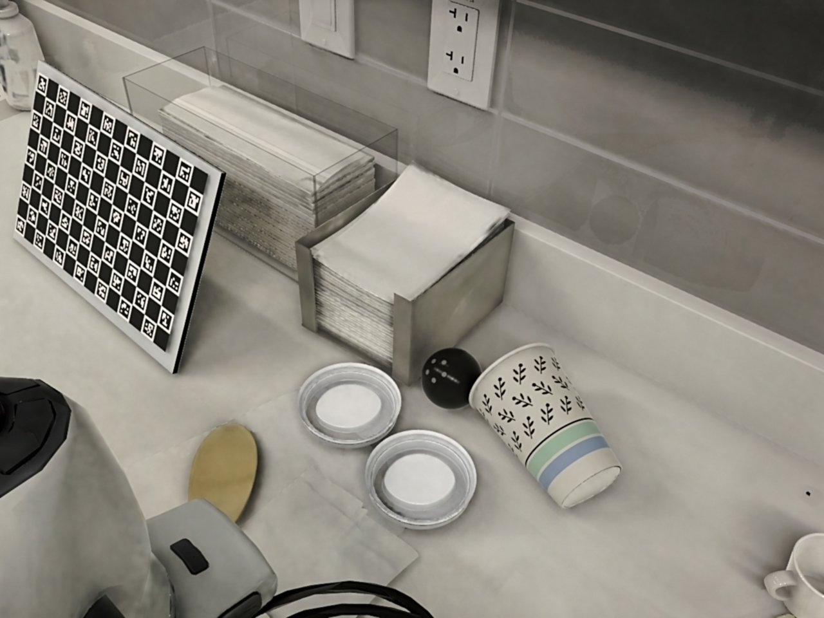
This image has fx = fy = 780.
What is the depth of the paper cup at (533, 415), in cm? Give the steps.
Physical span ≈ 13.7 cm
Opposite edges: (500, 357), (583, 501)
Span in pixels = √((583 − 500)² + (501 − 357)²) = 166 px
Distance from the camera = focal length × physical span ÷ span in pixels = 780 × 13.7 ÷ 166 = 64.4 cm
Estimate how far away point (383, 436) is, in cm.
68.7
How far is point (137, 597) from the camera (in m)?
0.287
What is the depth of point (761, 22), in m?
0.543
